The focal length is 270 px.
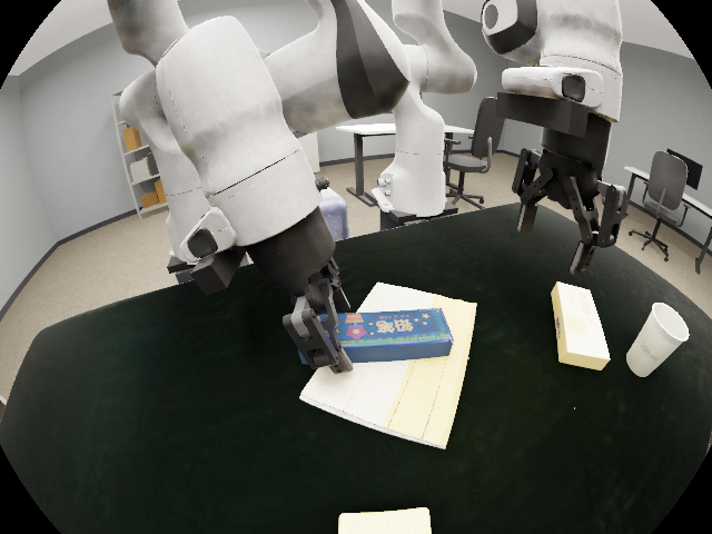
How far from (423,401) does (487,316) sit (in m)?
0.167

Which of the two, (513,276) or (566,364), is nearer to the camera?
(566,364)

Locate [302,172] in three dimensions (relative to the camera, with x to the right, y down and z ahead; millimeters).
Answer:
(-40, -69, 191)

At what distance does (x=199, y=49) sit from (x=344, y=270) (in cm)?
37.4

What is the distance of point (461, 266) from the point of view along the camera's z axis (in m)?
0.448

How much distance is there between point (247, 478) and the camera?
182mm

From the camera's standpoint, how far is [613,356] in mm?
249

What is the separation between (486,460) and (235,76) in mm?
363

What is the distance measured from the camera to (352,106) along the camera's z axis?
0.197 meters

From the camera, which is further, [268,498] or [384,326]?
[384,326]

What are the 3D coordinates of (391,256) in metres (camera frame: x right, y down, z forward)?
(0.062, -0.019, 0.482)

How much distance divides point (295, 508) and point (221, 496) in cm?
6.9

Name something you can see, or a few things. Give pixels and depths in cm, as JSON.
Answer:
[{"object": "blue pencil case", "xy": [365, 329], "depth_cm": 29.4}, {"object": "white cup", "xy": [643, 352], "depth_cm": 20.3}]

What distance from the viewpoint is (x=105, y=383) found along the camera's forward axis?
0.242 metres

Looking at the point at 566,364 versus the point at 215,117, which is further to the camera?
the point at 566,364

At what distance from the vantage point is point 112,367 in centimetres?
26.7

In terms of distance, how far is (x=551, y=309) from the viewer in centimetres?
34.2

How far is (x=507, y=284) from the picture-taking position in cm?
40.1
